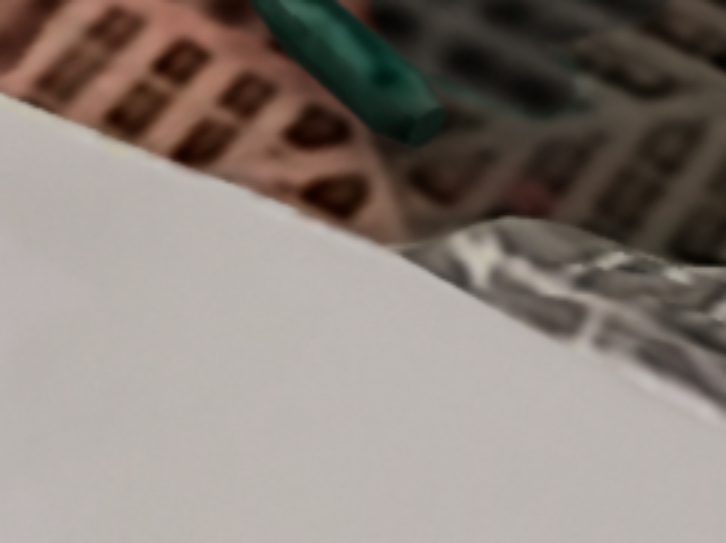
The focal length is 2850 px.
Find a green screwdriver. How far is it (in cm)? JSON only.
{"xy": [295, 19], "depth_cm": 112.1}
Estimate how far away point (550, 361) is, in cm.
102.4
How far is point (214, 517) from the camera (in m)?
0.964
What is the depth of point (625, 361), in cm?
102.3
